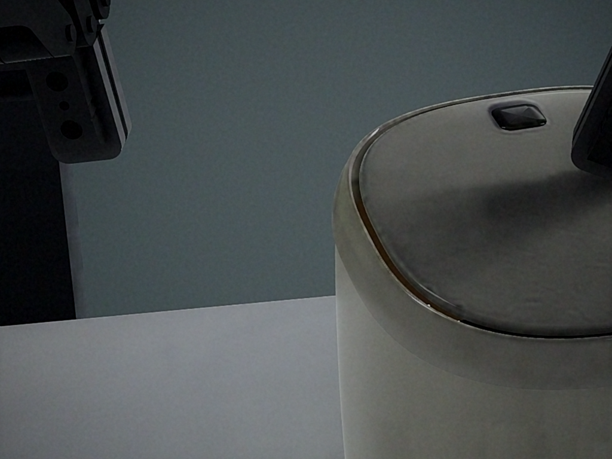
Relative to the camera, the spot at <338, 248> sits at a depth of 57.2 cm.
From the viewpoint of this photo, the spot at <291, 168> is 245.8 cm away.
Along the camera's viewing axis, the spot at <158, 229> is 234.5 cm out.
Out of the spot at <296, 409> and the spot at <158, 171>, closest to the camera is the spot at <296, 409>.
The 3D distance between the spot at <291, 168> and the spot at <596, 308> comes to 194.1 cm.
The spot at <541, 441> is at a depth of 52.4 cm.
